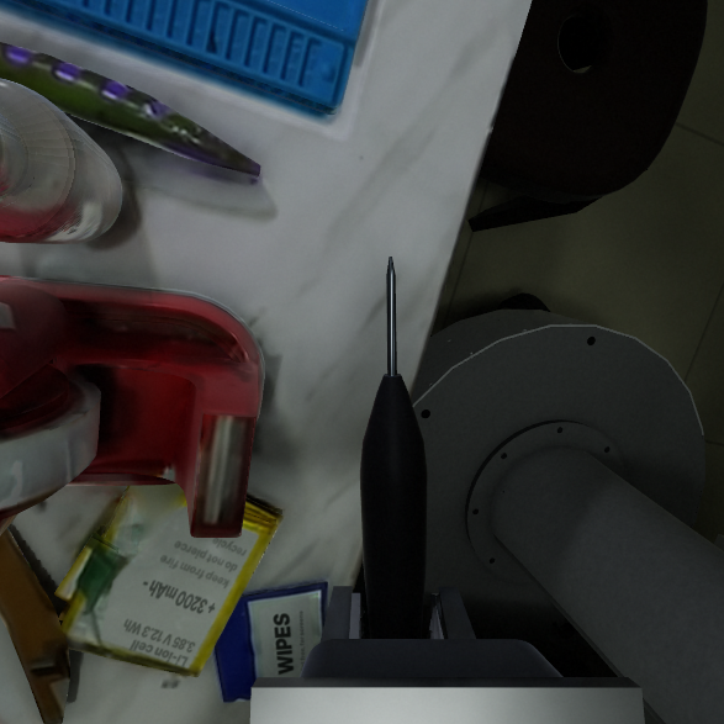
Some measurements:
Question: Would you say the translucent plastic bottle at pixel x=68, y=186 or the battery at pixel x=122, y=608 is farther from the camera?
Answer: battery

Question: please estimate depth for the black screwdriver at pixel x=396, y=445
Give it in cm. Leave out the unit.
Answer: 10.6

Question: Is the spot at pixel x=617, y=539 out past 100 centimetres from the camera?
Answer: no

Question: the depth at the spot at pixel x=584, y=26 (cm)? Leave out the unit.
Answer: 73.1

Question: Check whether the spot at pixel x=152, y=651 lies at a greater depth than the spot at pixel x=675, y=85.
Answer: no

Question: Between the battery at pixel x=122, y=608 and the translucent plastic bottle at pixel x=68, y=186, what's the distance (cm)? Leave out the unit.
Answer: 17.3

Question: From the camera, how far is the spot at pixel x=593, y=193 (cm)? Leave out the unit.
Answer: 57.7

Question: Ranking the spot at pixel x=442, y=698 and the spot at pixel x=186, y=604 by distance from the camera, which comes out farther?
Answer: spot at pixel x=186, y=604

